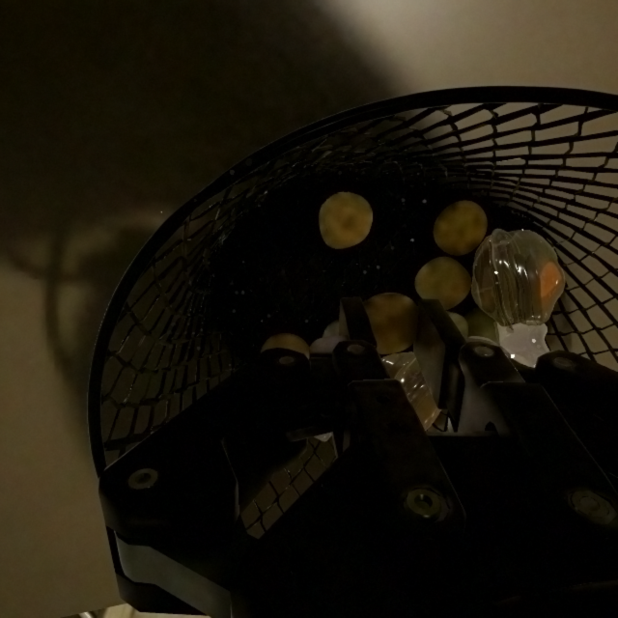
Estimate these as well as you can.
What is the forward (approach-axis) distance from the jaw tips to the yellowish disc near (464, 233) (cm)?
The yellowish disc near (464, 233) is 5.0 cm ahead.
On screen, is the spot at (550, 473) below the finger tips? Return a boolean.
True.
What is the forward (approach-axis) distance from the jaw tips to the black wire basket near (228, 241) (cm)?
The black wire basket near (228, 241) is 5.4 cm ahead.
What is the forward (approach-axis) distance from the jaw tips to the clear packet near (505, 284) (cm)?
The clear packet near (505, 284) is 3.3 cm ahead.
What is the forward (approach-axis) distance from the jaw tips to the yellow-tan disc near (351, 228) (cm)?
The yellow-tan disc near (351, 228) is 4.8 cm ahead.
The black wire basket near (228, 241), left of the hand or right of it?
The black wire basket near (228, 241)? left.
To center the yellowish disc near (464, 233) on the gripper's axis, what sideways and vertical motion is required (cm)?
To line the gripper up with the yellowish disc near (464, 233) in its own frame, it should move 4.2 cm right and 2.1 cm up.
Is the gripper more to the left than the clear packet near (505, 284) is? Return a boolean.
True
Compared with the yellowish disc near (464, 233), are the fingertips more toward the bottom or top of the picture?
The fingertips are closer to the bottom edge than the yellowish disc near (464, 233).
